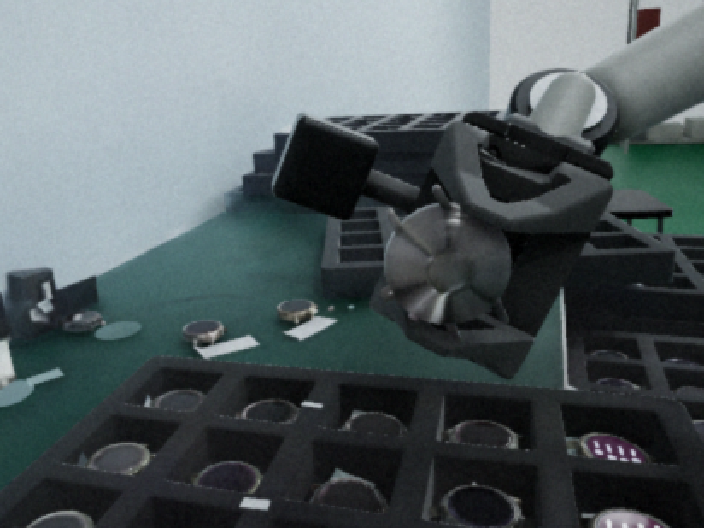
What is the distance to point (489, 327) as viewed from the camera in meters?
0.270

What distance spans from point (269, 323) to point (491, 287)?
18.48 inches

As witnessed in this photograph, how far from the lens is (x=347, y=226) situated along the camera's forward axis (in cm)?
91.7

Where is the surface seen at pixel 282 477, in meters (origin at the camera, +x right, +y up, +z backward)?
(-0.039, -0.118, -0.360)

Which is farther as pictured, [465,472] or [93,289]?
[93,289]

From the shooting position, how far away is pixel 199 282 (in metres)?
0.797

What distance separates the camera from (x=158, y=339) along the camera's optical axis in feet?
2.078

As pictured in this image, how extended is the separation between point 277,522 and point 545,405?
0.629 feet

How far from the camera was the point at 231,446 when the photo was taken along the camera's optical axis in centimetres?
41.1

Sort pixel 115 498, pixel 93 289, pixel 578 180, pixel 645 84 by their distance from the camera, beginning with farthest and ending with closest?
pixel 93 289 → pixel 645 84 → pixel 115 498 → pixel 578 180

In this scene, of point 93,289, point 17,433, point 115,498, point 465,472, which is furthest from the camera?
point 93,289

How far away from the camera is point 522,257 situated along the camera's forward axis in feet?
0.907

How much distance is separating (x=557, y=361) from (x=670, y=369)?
0.726 feet

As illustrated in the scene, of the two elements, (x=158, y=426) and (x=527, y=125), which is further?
(x=158, y=426)

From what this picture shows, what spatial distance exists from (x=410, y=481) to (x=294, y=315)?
0.318 metres

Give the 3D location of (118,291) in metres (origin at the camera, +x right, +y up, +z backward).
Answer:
(-0.287, -0.034, -0.776)

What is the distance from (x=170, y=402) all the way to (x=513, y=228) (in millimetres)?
334

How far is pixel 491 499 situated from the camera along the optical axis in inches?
14.16

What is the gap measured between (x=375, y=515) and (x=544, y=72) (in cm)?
28.2

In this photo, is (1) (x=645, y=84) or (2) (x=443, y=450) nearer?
(2) (x=443, y=450)

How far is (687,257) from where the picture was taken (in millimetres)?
1005

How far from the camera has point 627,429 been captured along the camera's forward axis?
0.429 meters

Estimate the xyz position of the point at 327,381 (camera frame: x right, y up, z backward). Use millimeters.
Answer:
(-19, -84, -465)
